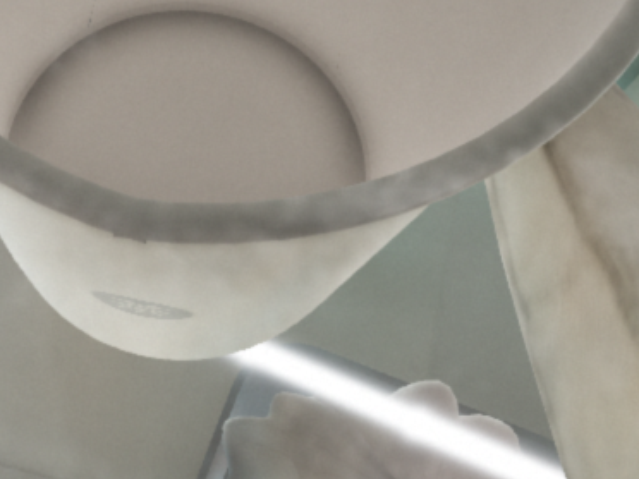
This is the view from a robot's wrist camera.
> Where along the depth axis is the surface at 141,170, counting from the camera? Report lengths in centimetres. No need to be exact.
Around 16 centimetres
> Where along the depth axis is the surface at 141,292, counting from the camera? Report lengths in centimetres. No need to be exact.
Around 11 centimetres
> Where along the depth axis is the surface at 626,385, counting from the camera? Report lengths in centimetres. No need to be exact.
Around 9 centimetres
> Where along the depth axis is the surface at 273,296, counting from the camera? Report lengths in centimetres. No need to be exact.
Around 11 centimetres
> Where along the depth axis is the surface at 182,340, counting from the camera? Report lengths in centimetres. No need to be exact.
Around 14 centimetres
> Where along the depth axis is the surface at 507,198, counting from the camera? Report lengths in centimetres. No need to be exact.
Around 12 centimetres
